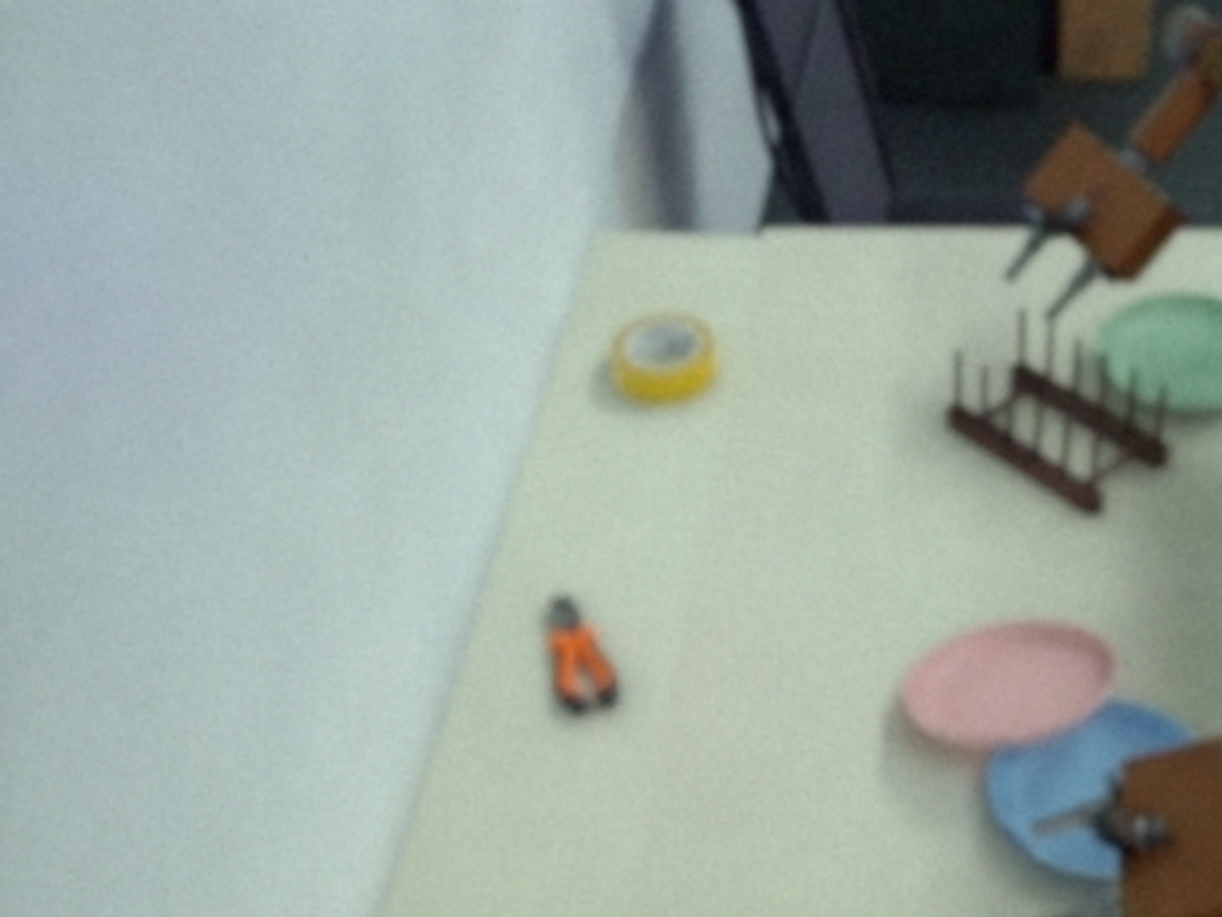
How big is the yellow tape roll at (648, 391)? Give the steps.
Real size ≈ 11.2 cm
Opposite edges: (612, 365), (716, 353)
Size in pixels = √((716 - 612)² + (365 - 353)²) = 105 px
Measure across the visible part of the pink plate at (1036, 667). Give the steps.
Real size ≈ 18.7 cm
Opposite edges: (903, 684), (1111, 684)
Size in pixels = 1111 - 903 = 208 px
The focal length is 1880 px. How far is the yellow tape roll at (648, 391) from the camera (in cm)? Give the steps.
Distance = focal length · real size / size in pixels = 1880 · 11.2 / 105 = 200.5 cm
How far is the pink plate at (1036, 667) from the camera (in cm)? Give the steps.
Distance = focal length · real size / size in pixels = 1880 · 18.7 / 208 = 169.0 cm
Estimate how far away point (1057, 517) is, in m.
1.883
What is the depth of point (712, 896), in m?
1.575
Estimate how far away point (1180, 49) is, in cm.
183.9
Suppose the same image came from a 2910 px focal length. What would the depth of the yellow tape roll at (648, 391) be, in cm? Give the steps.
Distance = focal length · real size / size in pixels = 2910 · 11.2 / 105 = 310.4 cm
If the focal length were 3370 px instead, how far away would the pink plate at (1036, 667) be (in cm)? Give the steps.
Distance = focal length · real size / size in pixels = 3370 · 18.7 / 208 = 303.0 cm
